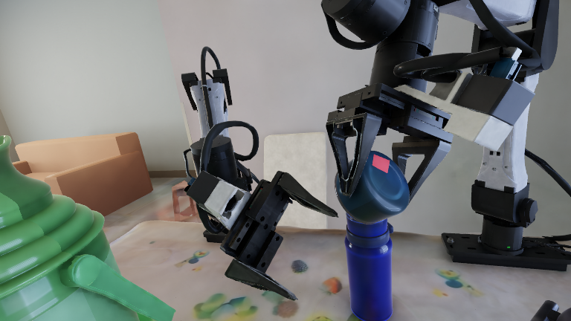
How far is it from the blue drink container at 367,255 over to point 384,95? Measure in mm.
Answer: 258
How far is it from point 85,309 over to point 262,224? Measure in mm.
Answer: 175
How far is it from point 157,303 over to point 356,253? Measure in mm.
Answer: 276
